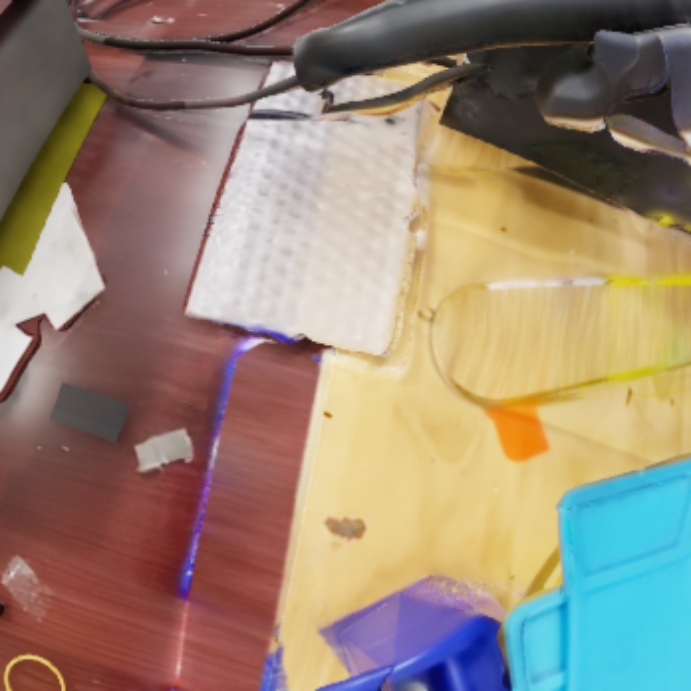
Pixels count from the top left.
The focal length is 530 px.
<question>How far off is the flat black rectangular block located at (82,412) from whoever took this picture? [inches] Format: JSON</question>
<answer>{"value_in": 9.4}</answer>
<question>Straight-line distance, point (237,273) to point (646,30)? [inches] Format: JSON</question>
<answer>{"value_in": 8.2}</answer>
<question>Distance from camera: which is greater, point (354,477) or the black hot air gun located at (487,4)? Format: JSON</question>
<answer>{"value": "point (354,477)"}</answer>
